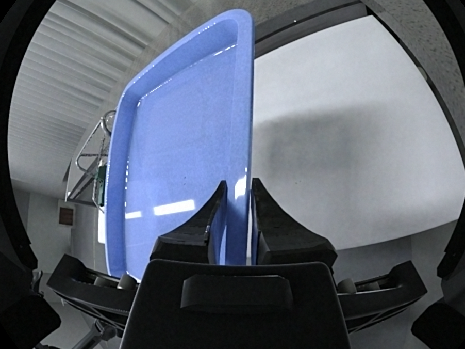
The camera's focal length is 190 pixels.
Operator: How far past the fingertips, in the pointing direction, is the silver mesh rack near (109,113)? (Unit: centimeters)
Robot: Still 21.6 cm.
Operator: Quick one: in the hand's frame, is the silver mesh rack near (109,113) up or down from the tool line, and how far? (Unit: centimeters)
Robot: You'd move 1.5 cm up.
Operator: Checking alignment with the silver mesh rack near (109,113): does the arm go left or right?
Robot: left
